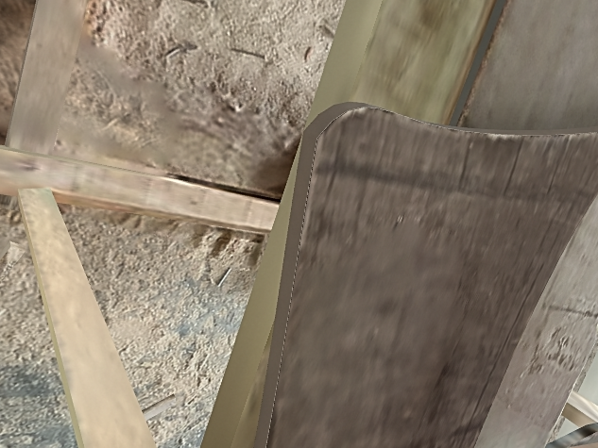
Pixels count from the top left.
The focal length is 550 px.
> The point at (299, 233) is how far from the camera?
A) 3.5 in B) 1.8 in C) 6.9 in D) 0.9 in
C)
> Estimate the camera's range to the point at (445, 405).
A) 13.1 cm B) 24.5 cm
B)
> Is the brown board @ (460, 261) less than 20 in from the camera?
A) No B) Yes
B)
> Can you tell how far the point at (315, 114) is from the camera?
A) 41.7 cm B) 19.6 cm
B)
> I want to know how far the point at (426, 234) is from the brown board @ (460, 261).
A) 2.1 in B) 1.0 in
B)
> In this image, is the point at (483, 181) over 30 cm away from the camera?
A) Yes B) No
B)
